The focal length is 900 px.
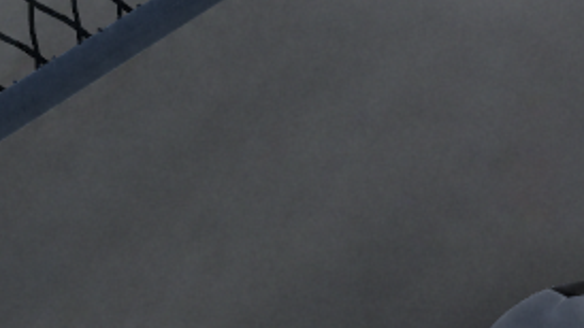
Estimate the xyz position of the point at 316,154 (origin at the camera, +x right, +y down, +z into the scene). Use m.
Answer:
(0.005, -0.002, 0.196)

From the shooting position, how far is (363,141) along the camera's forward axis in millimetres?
196

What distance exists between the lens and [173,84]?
0.764ft

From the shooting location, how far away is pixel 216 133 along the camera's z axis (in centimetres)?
21.2

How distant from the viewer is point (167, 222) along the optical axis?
19.1cm

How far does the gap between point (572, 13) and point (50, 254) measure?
0.129 meters

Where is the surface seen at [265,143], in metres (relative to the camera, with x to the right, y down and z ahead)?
(-0.006, -0.005, 0.204)

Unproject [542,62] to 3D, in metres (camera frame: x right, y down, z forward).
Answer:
(0.053, -0.022, 0.201)

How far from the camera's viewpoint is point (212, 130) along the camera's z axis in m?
0.213

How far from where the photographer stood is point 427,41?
218 millimetres

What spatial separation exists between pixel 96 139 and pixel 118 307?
0.060 metres

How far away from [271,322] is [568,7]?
10.5 centimetres

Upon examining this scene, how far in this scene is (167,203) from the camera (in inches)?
7.73

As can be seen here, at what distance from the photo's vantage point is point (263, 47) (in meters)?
0.235

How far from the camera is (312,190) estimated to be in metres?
0.188

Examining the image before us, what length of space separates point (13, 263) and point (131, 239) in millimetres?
28
